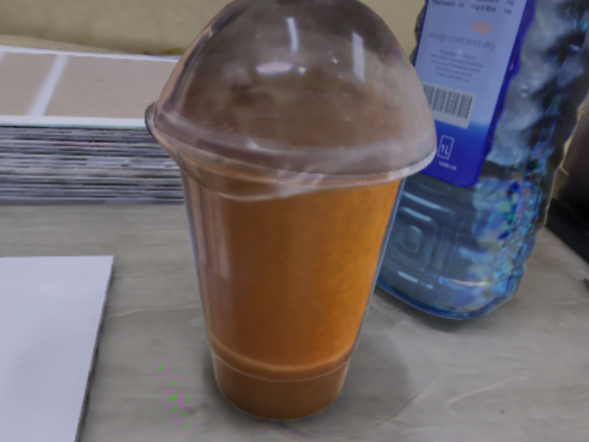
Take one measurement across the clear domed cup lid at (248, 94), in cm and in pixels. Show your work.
True size ≈ 7.5 cm
Opposite edges: (152, 103), (418, 79)
Size in pixels = √((418 - 152)² + (103 - 79)²) = 267 px
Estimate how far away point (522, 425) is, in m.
0.217
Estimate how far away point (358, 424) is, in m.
0.209
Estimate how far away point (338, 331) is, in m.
0.182
